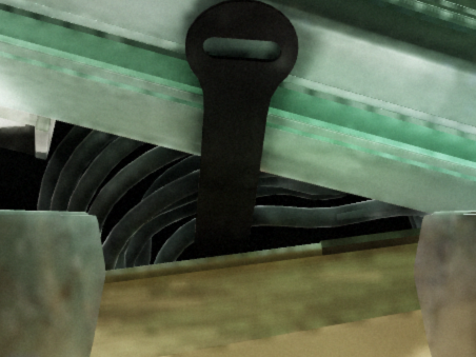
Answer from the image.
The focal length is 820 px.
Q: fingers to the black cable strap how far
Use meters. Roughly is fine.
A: 0.05 m
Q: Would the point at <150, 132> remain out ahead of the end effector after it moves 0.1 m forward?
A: No
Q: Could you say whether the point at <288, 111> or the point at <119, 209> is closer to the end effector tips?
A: The point at <288, 111>
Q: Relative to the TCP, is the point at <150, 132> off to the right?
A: No
